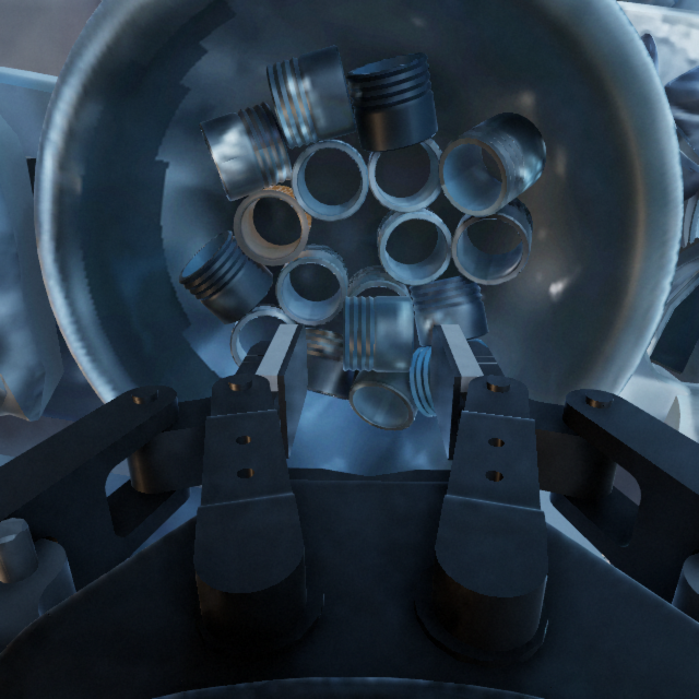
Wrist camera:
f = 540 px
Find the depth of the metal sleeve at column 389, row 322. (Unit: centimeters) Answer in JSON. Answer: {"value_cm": 19.1}
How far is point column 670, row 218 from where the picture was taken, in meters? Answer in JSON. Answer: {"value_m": 0.164}
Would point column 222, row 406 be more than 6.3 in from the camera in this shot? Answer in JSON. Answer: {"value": false}
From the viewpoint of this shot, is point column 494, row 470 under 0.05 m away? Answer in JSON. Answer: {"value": false}
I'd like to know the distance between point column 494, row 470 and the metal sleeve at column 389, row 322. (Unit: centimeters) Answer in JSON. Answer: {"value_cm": 11.7}
